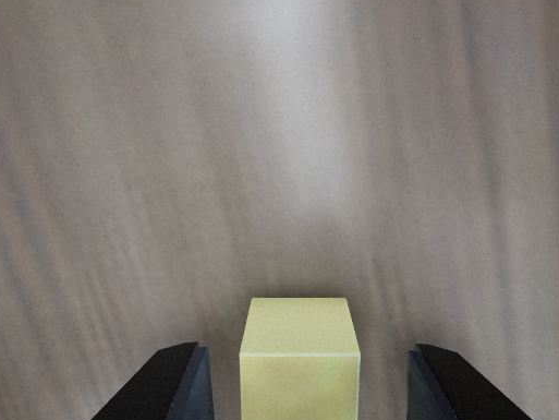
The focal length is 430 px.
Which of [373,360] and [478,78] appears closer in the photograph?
[478,78]

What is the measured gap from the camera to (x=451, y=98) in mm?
116

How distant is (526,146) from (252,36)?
0.082 m

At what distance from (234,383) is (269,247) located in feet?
0.156

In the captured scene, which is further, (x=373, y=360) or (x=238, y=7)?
(x=373, y=360)

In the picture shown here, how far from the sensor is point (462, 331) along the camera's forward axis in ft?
0.435

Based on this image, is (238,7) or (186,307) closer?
(238,7)

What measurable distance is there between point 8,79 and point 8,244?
47 mm

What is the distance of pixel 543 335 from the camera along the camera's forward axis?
132mm

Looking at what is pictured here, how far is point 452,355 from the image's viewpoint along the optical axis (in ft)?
0.341

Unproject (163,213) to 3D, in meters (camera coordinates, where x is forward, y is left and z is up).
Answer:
(0.127, 0.033, -0.001)

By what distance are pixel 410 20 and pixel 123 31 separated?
0.075m

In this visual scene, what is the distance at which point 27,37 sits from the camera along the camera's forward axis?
117 mm

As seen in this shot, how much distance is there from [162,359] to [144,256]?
3.7cm

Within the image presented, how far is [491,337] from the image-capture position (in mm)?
133

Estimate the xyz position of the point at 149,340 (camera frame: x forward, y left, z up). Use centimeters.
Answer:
(13.7, 4.0, -4.1)

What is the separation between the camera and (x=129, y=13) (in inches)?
4.49

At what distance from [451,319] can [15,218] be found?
0.134 meters

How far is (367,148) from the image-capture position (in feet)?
0.394

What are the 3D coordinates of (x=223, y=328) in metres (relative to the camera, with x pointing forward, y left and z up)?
(0.135, 0.017, -0.037)

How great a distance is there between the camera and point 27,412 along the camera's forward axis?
0.145m
